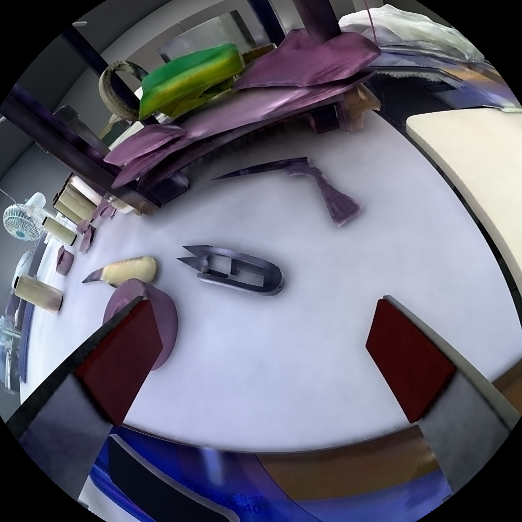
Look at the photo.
> Which way to the pink cloth near (302, 88) from the tool tip, left or right? Answer in JSON.
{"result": "right"}
> Next target the spot at pixel (203, 81): what gripper-frame move gets the fingertips there? I need it in cm. Answer in JSON. Positive means right and up and forward.
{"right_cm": -6.5, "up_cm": 18.8, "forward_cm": 15.3}
> By how much should the gripper move forward to bring its tips level with the spot at pixel (252, 267)? I need it in cm. Answer in JSON.
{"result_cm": 8.4}
> I need to center on the spot at pixel (329, 263). Shift left or right? Answer in JSON.
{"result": "right"}
